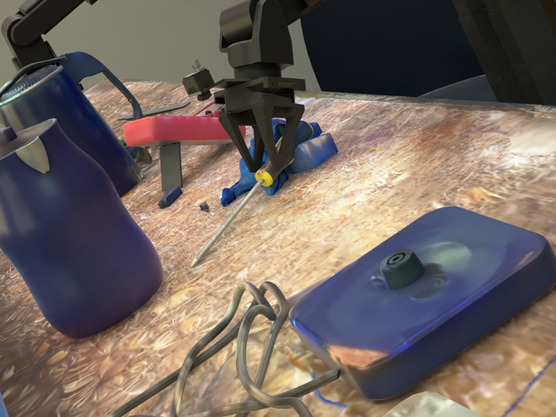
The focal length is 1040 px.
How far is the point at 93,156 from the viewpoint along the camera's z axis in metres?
1.607

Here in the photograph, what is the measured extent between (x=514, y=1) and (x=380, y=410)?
121.5cm

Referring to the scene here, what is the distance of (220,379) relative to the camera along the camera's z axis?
864mm

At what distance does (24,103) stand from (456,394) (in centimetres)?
107.5

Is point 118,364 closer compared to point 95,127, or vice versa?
point 118,364

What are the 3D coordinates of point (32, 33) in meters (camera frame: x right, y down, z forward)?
(-0.448, -0.320, 1.892)

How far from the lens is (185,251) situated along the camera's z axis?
1.221 meters

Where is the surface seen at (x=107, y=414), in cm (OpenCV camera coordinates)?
(-15.1, 18.2, 91.8)

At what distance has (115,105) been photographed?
253.1cm

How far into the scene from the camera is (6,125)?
161.3cm

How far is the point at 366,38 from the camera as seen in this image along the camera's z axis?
2.930 meters

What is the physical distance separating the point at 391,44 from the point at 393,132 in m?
1.752

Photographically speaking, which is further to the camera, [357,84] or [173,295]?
[357,84]

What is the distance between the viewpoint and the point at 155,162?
68.29 inches

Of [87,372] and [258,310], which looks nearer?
[258,310]

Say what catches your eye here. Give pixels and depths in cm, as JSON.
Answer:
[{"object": "looped power cord", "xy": [259, 306], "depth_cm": 82.7}, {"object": "blue kettle", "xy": [81, 290], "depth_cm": 108.5}, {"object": "red digital multimeter", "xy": [195, 131], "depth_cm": 149.5}, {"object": "grey metal flat file", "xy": [164, 109], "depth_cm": 210.2}]

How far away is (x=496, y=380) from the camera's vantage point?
2.161 ft

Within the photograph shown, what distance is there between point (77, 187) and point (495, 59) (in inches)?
40.16
